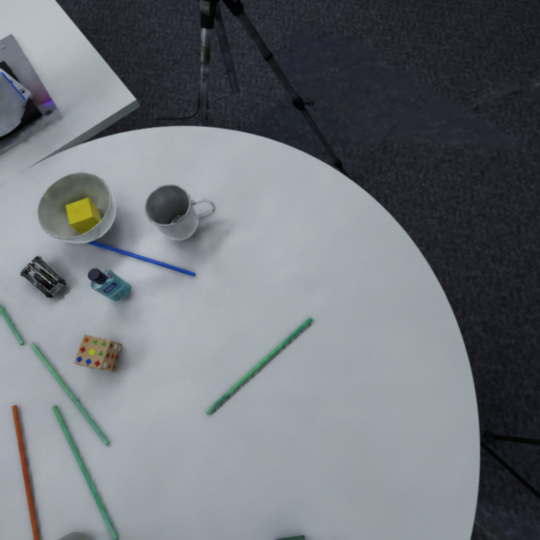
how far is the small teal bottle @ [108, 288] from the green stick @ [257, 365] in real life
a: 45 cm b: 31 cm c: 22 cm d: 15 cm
b
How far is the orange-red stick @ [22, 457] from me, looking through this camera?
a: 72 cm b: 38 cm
a
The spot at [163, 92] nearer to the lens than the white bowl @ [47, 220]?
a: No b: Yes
a
